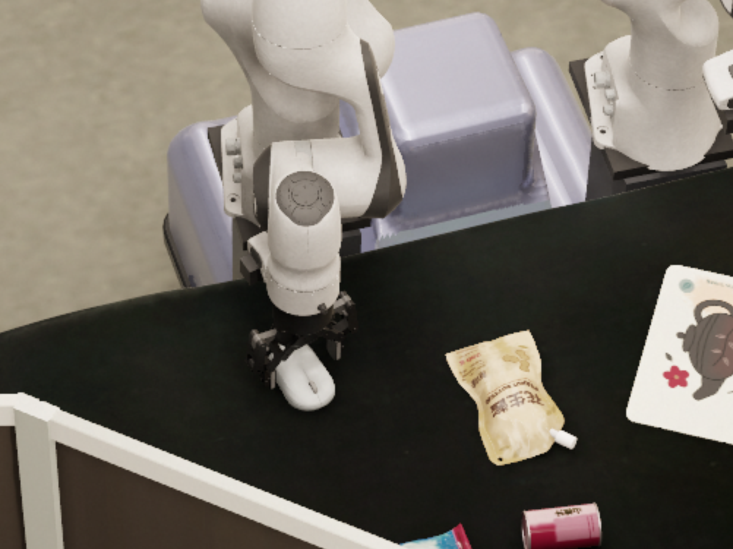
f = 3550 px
Camera-wise, the surface at (177, 189) or the pink can at (542, 535), which is closer?
the pink can at (542, 535)
Please report the distance between the lens and the surface at (707, 150). Report lengths in meters.
4.68 meters
Give me the depth of the beige spouted pouch at (501, 394). Report lengths in meters.
4.41 meters
How far back from the lens is the surface at (344, 213) in meters?
4.26 meters
Say the depth of the surface at (505, 290). Report lengths in meters.
4.54 meters
Estimate the distance from the camera to the surface at (476, 482). Report lengths in meters.
4.35 meters
